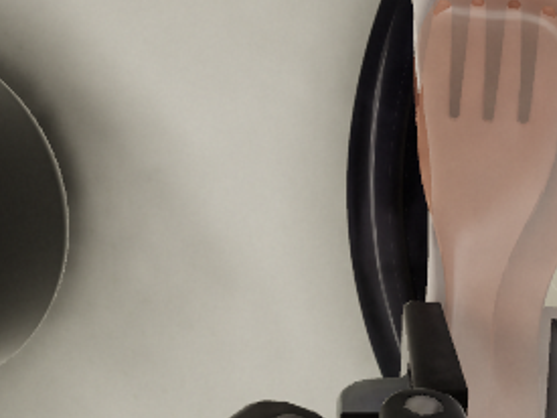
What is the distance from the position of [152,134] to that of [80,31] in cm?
3.8

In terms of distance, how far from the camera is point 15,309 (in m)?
0.249

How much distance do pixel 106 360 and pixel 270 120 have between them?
0.089 m

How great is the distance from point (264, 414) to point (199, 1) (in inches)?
6.58

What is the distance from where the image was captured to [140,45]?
10.55 inches

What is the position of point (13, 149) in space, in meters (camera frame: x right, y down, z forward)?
(-0.071, -0.016, 0.249)

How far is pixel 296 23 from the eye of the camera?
0.254m

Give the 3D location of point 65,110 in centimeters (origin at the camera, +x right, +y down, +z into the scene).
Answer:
(-6.4, -2.9, 27.7)

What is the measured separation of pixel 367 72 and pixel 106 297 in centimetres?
11.1

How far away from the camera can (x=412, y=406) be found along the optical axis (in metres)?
0.122

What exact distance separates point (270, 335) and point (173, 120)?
0.225ft

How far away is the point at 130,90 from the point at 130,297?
62mm

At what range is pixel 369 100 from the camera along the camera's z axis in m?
0.218

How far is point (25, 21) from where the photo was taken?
10.96 inches

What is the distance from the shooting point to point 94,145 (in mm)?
275

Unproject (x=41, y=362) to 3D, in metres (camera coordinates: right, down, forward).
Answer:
(-0.073, 0.047, 0.285)

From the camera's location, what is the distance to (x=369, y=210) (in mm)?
220

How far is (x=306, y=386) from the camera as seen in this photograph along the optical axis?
26.1cm
